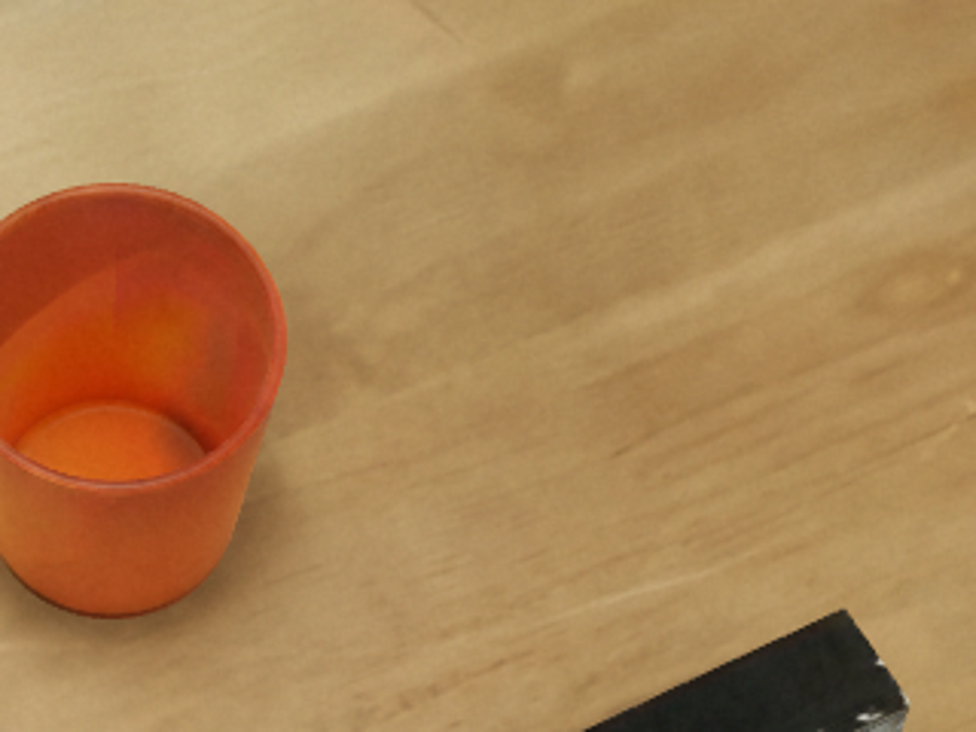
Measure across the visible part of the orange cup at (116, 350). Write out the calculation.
True size: about 10.0 cm
Opposite edges: (70, 186), (186, 594)
Apparent size = sqrt((186 - 70)^2 + (594 - 186)^2) = 424 px
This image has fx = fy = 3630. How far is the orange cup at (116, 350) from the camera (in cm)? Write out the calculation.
Depth = focal length * true size / apparent size = 3630 * 10.0 / 424 = 85.6 cm
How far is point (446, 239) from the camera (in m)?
0.897
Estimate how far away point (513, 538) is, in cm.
85.8
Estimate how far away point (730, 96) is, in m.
0.915
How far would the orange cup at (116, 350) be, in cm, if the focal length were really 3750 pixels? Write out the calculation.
Depth = focal length * true size / apparent size = 3750 * 10.0 / 424 = 88.4 cm
